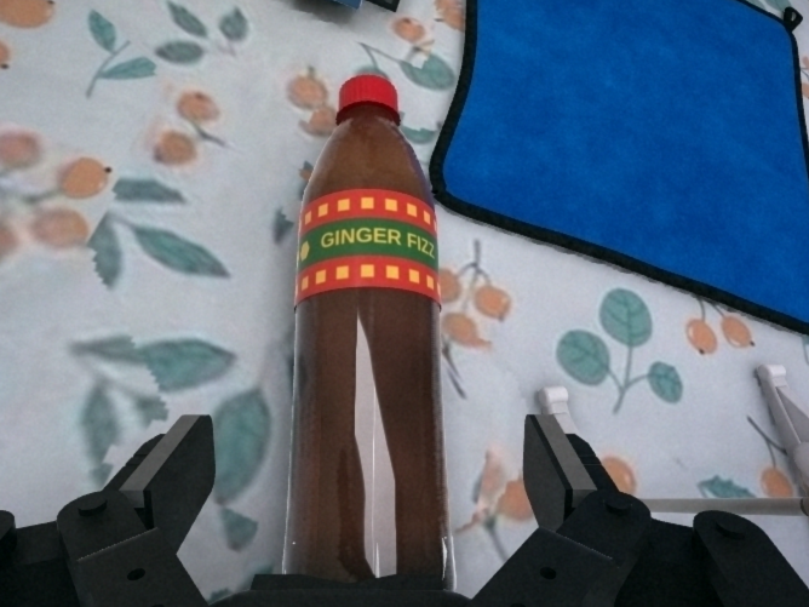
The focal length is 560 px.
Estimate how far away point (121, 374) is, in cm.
24.1
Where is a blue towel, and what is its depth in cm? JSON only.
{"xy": [567, 148], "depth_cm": 35.6}
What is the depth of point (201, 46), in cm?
31.7
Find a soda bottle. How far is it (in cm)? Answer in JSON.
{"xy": [356, 502], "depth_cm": 18.8}
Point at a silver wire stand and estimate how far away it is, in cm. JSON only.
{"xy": [804, 425], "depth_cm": 30.7}
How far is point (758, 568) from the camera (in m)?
0.091
